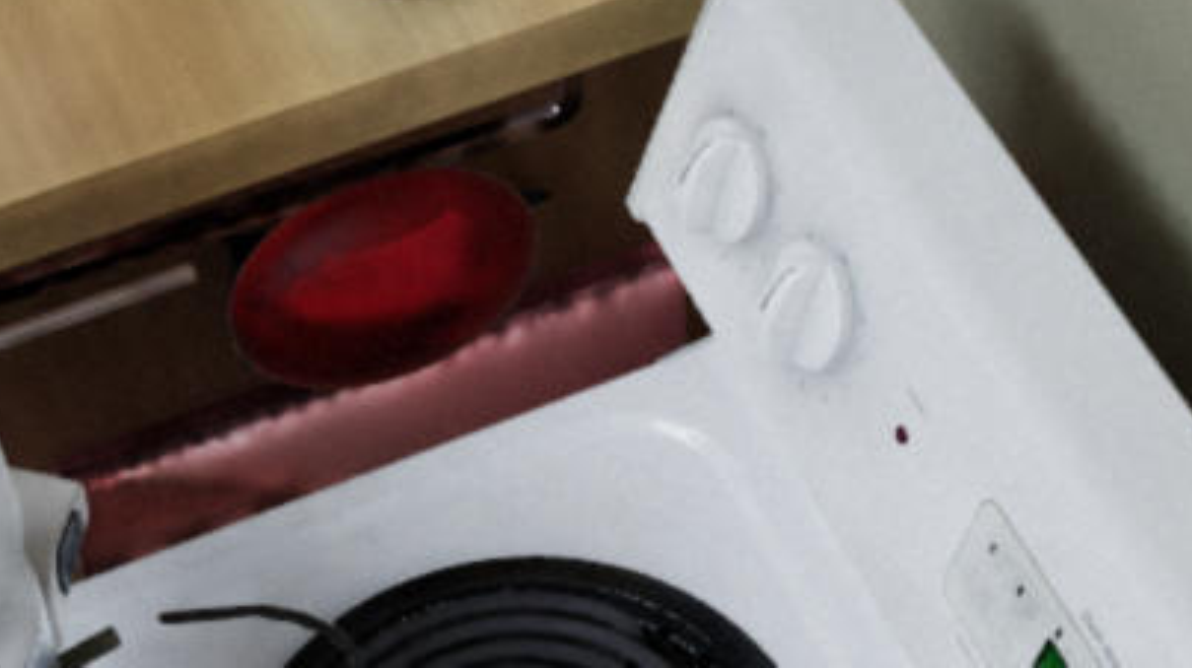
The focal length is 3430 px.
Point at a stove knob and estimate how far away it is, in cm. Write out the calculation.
Position in the image: (723, 211)
Edges: (717, 118), (717, 239)
Apparent size = 239 − 118 = 121 px
Actual size ≈ 4.9 cm
Distance from the camera = focal length × actual size ÷ apparent size = 3430 × 4.9 ÷ 121 = 138.9 cm
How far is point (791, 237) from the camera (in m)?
1.348
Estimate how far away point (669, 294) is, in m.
1.989
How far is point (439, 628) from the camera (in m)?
1.463
